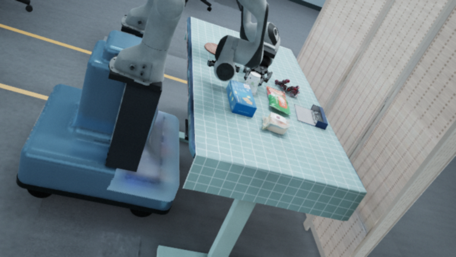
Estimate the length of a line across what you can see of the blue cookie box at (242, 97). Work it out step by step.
Real size ≈ 11.2 cm
Edge pixels: (228, 101), (252, 95)
Apparent size = √((252 − 228)² + (101 − 95)²) = 25 px
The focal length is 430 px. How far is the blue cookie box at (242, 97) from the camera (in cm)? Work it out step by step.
Depth = focal length × real size ÷ apparent size = 430 × 11.2 ÷ 25 = 192.6 cm
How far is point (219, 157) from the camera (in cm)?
146.5
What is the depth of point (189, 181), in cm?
149.1
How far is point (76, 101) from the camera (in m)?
2.218
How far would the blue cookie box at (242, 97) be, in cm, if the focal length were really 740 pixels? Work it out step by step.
Depth = focal length × real size ÷ apparent size = 740 × 11.2 ÷ 25 = 331.5 cm
